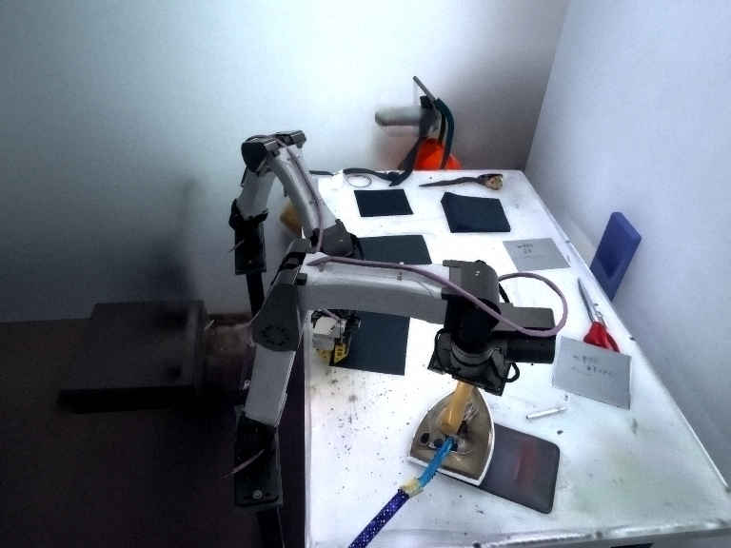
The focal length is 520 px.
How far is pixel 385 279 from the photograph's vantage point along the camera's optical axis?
0.62 m

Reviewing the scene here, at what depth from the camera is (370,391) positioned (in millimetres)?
1057

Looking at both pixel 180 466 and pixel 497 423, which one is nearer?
pixel 497 423

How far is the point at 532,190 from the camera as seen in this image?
1673 mm

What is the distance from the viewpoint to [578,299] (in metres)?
1.29

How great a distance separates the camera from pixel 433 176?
1721mm

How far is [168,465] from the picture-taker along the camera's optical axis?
1.75m

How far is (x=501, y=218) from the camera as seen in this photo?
153.0 cm

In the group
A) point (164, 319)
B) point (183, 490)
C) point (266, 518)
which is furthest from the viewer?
point (164, 319)

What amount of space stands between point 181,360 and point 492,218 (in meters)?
1.23

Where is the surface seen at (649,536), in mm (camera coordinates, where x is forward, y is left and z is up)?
(867, -473, -437)

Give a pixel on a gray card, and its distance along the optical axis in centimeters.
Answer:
(544, 250), 143.1 centimeters

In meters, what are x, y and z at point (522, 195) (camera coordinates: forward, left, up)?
(1.649, -0.496, 0.249)

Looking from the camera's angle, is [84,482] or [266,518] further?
[84,482]

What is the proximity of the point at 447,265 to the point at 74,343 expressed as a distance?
200.4cm

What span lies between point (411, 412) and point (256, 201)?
59.5 cm

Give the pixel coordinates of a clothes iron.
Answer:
[461,437]

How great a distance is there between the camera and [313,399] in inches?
40.87

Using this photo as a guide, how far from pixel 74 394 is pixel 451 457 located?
1.49 metres
